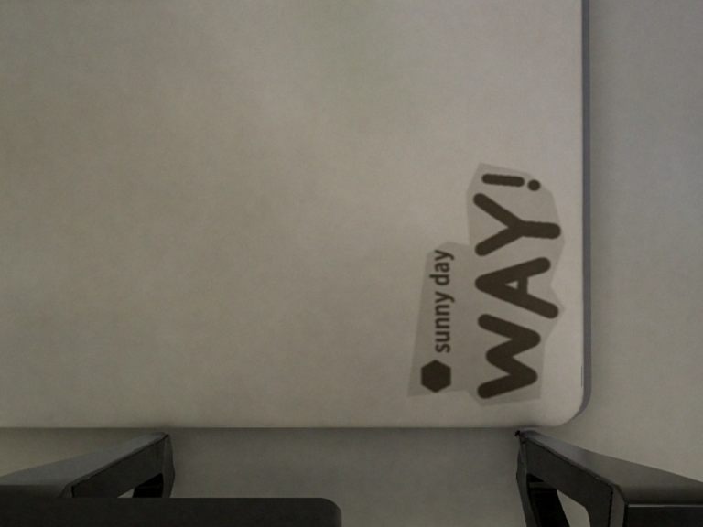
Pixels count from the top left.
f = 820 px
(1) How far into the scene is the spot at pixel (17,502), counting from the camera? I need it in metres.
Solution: The camera is 0.136 m from the spot at pixel (17,502).
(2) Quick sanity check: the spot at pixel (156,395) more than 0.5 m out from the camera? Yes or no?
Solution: No
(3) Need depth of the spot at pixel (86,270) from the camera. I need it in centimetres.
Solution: It's roughly 21.6 cm from the lens.
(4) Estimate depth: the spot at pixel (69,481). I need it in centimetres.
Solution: 14.7 cm from the camera.
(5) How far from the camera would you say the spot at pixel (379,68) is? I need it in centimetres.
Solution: I'd say 21.9 cm.
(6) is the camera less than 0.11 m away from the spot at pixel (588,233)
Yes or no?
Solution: No
